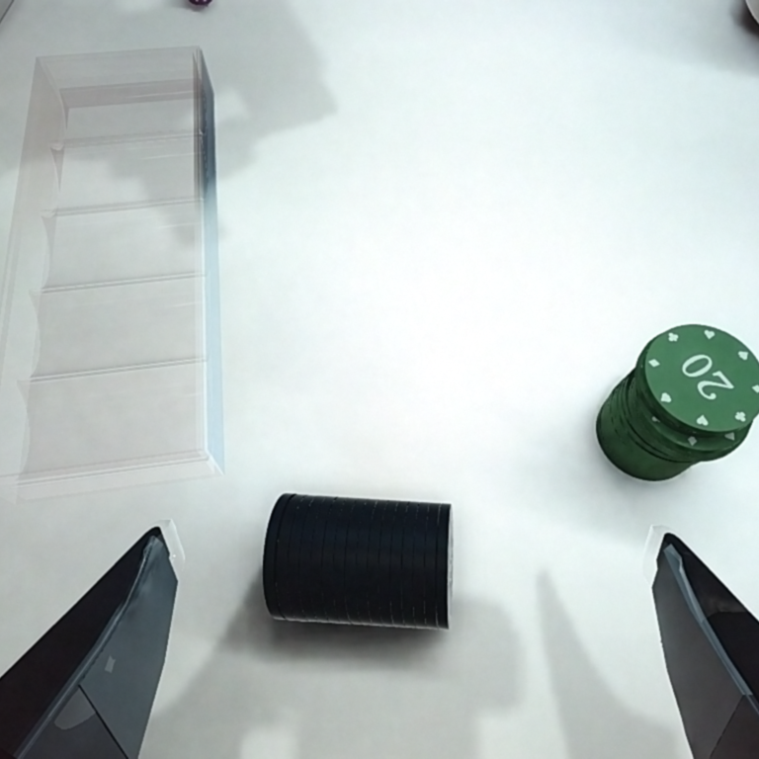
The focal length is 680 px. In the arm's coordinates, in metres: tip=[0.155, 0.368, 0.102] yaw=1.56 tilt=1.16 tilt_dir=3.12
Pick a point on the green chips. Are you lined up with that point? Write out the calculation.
Green chips: at (611, 425)
Spot straight below the gripper: (408, 636)
Offset right in the image ~ 0.070 m
Offset up in the image ~ 0.069 m
Image right, in the arm's axes = (cos(yaw), sin(yaw)) = (cos(1.56), sin(1.56)) = (0.011, 1.000)
Image up, in the arm's axes = (-sin(yaw), cos(yaw)) = (-1.000, 0.011)
Move = offset right * image right + offset up * image up = 0.070 * (0.011, 1.000) + 0.069 * (-1.000, 0.011) = (-0.068, 0.071) m
New position = tip + move = (0.155, 0.368) + (-0.068, 0.071) = (0.087, 0.439) m
Length of the move = sqrt((-0.068)**2 + 0.071**2) = 0.098 m
Lined up (within 0.02 m)? 0.098 >= 0.02, so no
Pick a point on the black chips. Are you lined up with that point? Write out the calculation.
Black chips: at (367, 554)
Spot straight below the gripper: (408, 636)
Offset right in the image ~ -0.013 m
Offset up in the image ~ 0.018 m
Image right, in the arm's axes = (cos(yaw), sin(yaw)) = (cos(1.56), sin(1.56)) = (0.011, 1.000)
Image up, in the arm's axes = (-sin(yaw), cos(yaw)) = (-1.000, 0.011)
Move = offset right * image right + offset up * image up = -0.013 * (0.011, 1.000) + 0.018 * (-1.000, 0.011) = (-0.018, -0.013) m
New position = tip + move = (0.155, 0.368) + (-0.018, -0.013) = (0.137, 0.355) m
Length of the move = sqrt((-0.018)**2 + (-0.013)**2) = 0.022 m
Lined up (within 0.02 m)? 0.022 >= 0.02, so no
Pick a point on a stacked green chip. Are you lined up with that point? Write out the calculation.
Stacked green chip: at (706, 378)
Spot straight below the gripper: (408, 636)
Offset right in the image ~ 0.093 m
Offset up in the image ~ 0.072 m
Image right, in the arm's axes = (cos(yaw), sin(yaw)) = (cos(1.56), sin(1.56)) = (0.011, 1.000)
Image up, in the arm's axes = (-sin(yaw), cos(yaw)) = (-1.000, 0.011)
Move = offset right * image right + offset up * image up = 0.093 * (0.011, 1.000) + 0.072 * (-1.000, 0.011) = (-0.071, 0.094) m
New position = tip + move = (0.155, 0.368) + (-0.071, 0.094) = (0.084, 0.462) m
Length of the move = sqrt((-0.071)**2 + 0.094**2) = 0.118 m
Lined up (within 0.02 m)? 0.118 >= 0.02, so no
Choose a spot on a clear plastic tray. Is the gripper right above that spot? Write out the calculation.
Clear plastic tray: at (54, 416)
Spot straight below the gripper: (408, 636)
Offset right in the image ~ -0.132 m
Offset up in the image ~ 0.075 m
Image right, in the arm's axes = (cos(yaw), sin(yaw)) = (cos(1.56), sin(1.56)) = (0.011, 1.000)
Image up, in the arm's axes = (-sin(yaw), cos(yaw)) = (-1.000, 0.011)
Move = offset right * image right + offset up * image up = -0.132 * (0.011, 1.000) + 0.075 * (-1.000, 0.011) = (-0.076, -0.131) m
New position = tip + move = (0.155, 0.368) + (-0.076, -0.131) = (0.079, 0.237) m
Length of the move = sqrt((-0.076)**2 + (-0.131)**2) = 0.151 m
Lined up (within 0.02 m)? 0.151 >= 0.02, so no
